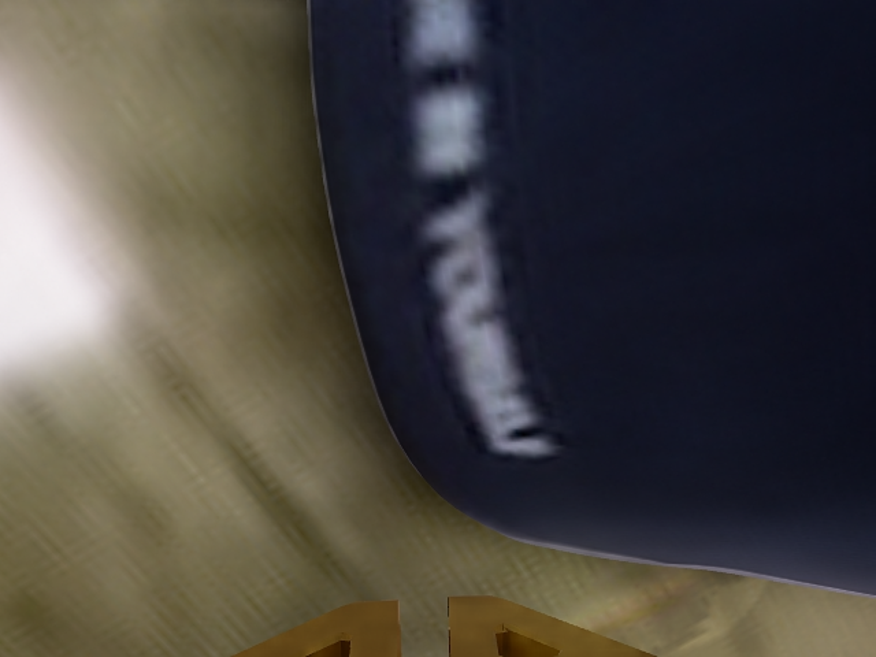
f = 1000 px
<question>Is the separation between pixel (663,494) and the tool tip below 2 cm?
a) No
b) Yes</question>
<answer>a</answer>
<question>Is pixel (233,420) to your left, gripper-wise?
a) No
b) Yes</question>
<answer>b</answer>
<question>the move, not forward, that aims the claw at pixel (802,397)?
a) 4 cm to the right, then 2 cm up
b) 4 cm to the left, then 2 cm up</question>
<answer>a</answer>
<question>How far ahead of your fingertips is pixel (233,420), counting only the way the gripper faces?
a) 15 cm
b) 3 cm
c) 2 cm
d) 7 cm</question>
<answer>b</answer>
